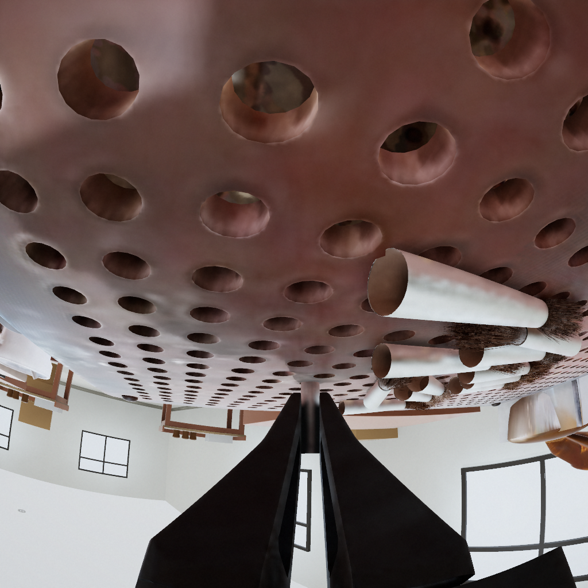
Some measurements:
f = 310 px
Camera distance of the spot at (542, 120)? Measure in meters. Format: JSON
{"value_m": 0.018}

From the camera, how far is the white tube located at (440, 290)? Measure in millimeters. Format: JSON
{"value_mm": 34}

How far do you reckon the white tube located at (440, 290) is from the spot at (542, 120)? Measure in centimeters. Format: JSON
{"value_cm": 2.3}

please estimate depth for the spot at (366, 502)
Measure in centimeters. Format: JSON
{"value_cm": 4.6}

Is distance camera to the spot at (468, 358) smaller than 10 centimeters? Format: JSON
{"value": true}

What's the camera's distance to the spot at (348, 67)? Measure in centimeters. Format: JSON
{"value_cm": 1.7}

